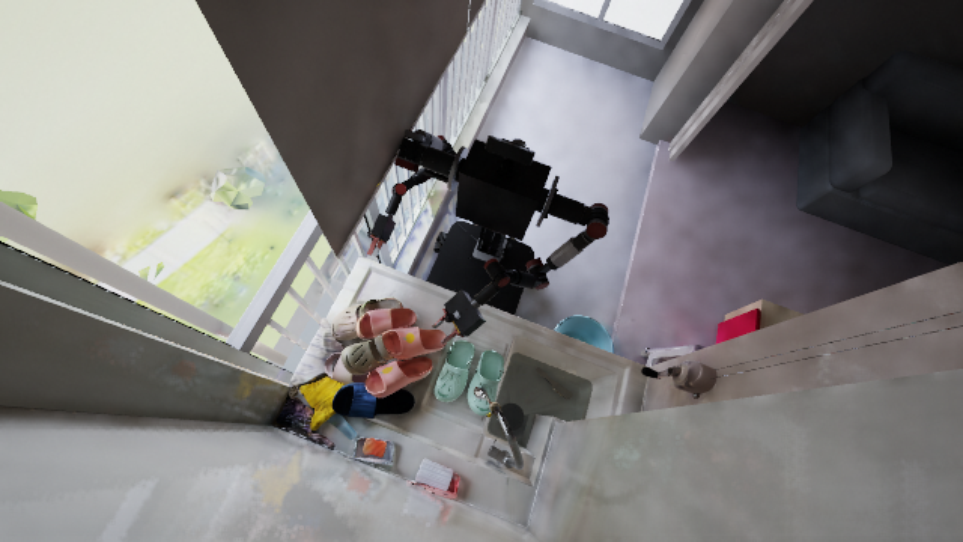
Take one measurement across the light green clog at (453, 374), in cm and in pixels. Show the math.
Physical size: about 23.6 cm
Endpoints: (444, 401), (466, 341)
Size in pixels = sqrt((466 - 444)^2 + (401 - 341)^2) = 64 px
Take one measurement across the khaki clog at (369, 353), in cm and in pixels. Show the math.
Physical size: about 14.4 cm
Endpoints: (344, 366), (384, 346)
Size in pixels = sqrt((384 - 344)^2 + (366 - 346)^2) = 45 px
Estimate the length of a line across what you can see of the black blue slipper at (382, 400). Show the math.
Physical size: about 27.8 cm
Endpoints: (332, 400), (414, 400)
Size in pixels = 414 - 332 = 82 px
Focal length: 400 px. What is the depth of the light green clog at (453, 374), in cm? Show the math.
Depth = focal length * physical size / size in pixels = 400 * 23.6 / 64 = 147.5 cm
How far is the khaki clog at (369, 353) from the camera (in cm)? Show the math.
Depth = focal length * physical size / size in pixels = 400 * 14.4 / 45 = 128.0 cm
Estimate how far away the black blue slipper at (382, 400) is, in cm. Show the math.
Depth = focal length * physical size / size in pixels = 400 * 27.8 / 82 = 135.6 cm
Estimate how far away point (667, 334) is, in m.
2.652
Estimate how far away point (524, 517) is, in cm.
132.4
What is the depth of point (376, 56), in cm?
112.6
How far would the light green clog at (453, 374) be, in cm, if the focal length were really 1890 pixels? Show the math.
Depth = focal length * physical size / size in pixels = 1890 * 23.6 / 64 = 696.9 cm
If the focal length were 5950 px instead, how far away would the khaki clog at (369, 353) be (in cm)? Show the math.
Depth = focal length * physical size / size in pixels = 5950 * 14.4 / 45 = 1904.0 cm
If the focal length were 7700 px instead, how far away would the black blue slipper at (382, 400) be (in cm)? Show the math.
Depth = focal length * physical size / size in pixels = 7700 * 27.8 / 82 = 2610.5 cm
